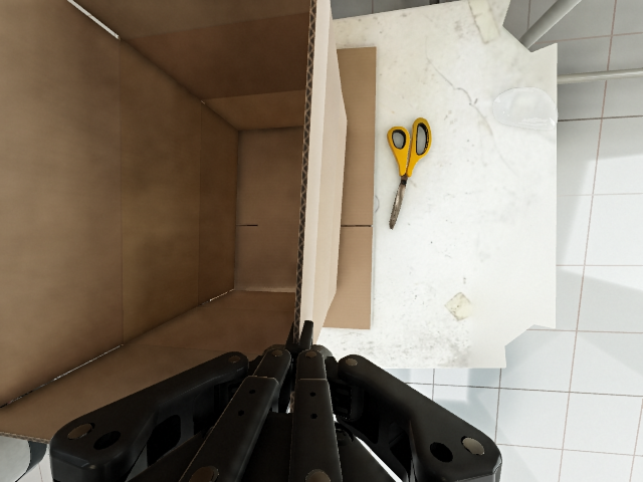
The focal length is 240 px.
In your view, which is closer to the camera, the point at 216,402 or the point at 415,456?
the point at 415,456

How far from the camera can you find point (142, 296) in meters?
0.29

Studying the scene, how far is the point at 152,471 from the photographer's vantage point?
60 millimetres

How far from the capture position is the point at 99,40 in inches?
9.03

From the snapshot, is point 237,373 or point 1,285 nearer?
point 237,373

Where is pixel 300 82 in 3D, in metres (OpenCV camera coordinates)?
(-0.029, -0.220, 0.329)

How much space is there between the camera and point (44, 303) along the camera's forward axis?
0.664 feet

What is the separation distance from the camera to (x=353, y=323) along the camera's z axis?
497 mm

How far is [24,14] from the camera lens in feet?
0.59

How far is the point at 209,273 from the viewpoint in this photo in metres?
0.43

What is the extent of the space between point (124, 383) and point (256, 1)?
14.01 inches

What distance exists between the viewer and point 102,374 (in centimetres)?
22.0

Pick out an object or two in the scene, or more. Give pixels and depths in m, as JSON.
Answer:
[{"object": "yellow handled scissors", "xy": [421, 123], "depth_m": 0.442}]

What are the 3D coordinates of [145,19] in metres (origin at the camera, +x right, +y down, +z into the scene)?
(-0.169, -0.212, 0.226)

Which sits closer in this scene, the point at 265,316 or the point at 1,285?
the point at 1,285

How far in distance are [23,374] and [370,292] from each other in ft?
1.48

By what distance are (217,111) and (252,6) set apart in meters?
0.23

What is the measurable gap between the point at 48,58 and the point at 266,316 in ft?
1.11
